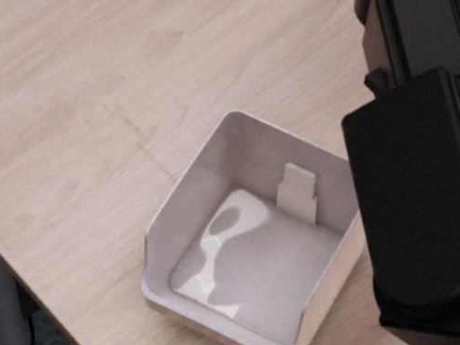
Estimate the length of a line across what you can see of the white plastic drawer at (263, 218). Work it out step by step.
True size ≈ 17.0 cm
Endpoints: (208, 335), (303, 138)
Size in the image = √((303 - 208)² + (335 - 138)²) = 219 px
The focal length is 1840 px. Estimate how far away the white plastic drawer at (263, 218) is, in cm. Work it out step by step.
Distance = focal length · true size / size in the image = 1840 · 17.0 / 219 = 142.8 cm
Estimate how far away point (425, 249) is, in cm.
114.0
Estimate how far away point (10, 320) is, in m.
1.797
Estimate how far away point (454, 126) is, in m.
1.162
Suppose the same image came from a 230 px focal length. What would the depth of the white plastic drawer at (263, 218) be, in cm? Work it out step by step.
Distance = focal length · true size / size in the image = 230 · 17.0 / 219 = 17.9 cm
